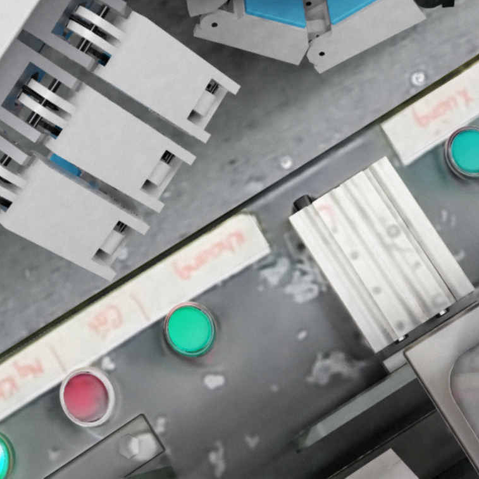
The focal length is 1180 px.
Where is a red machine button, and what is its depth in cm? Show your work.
Location: (88, 392)
Opposite edges: (87, 372), (87, 421)
Size in pixels = 421 - 372 = 49 px
Physical size ≈ 2.4 cm
Distance = focal length · physical size / size in pixels = 1180 · 2.4 / 49 = 57.8 cm
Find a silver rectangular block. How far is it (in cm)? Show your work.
Location: (369, 236)
Opposite edges: (338, 187), (425, 322)
Size in pixels = √((425 - 338)² + (322 - 187)²) = 161 px
Physical size ≈ 7.8 cm
Distance = focal length · physical size / size in pixels = 1180 · 7.8 / 161 = 57.2 cm
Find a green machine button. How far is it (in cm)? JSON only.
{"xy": [466, 149], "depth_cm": 59.4}
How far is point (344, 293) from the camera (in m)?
0.573
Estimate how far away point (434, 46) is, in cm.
70.2
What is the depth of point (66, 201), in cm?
42.7
